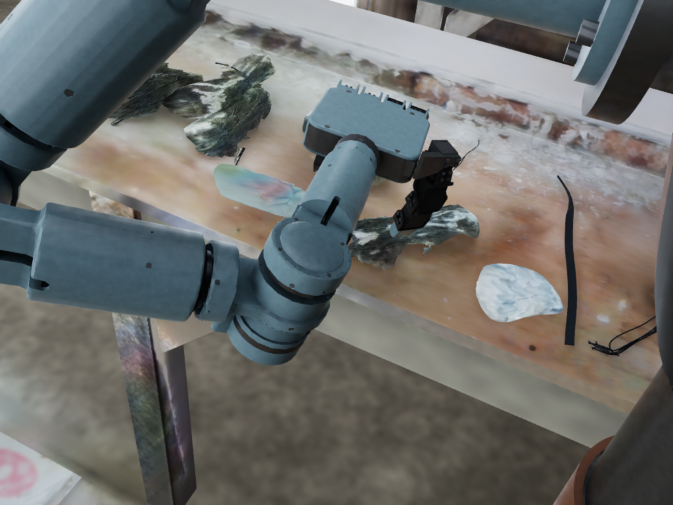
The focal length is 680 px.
From the tied black strands at pixel <626, 346> to the blue white scrap at pixel <510, 300> it is 5.1 in.
The black strip at pixel <570, 332> and the surface at <8, 483> differ in depth, and the closer of them is the black strip at pixel <570, 332>.
The camera sees the tied black strands at pixel <626, 346> at a depth of 28.5 in.
From where the picture was taken, the blue white scrap at pixel <510, 300> is about 28.8 in away.
The Euclidean distance from the surface at <269, 353> to the surface at <170, 106> measures 22.2 in.
The surface at <268, 338> appears at a camera distance of 20.0 in.
The estimated depth of the surface at <152, 278> from the camera is 17.5 in.
The distance from the camera to the surface at <36, 486> is 52.6 in.
